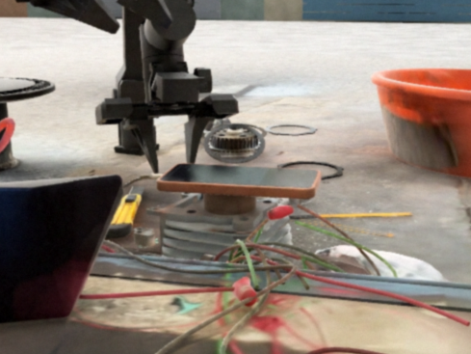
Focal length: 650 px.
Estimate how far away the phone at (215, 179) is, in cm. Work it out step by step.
Actual size ~ 17.1 cm
Edge pixels: (160, 177), (318, 184)
Size in the image = sqrt((318 - 160)**2 + (184 - 177)**2) = 158 px
Distance = focal length * actual size / size in the image = 650 * 17.1 / 158 = 70.3 cm
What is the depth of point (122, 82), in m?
1.16
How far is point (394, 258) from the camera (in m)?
0.69
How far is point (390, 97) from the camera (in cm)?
115.9
